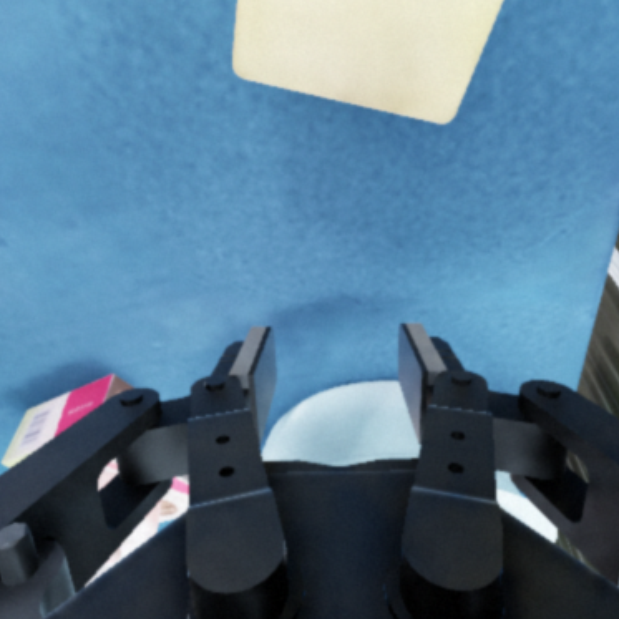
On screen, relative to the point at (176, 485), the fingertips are higher.
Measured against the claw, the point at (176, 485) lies left.
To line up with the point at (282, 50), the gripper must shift left.
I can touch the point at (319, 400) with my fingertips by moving 1 centimeter left, 12 centimeters down and 17 centimeters forward.
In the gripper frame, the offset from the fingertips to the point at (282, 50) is 2 centimeters left, 9 centimeters up and 1 centimeter forward.
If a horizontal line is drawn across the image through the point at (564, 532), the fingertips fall above it.
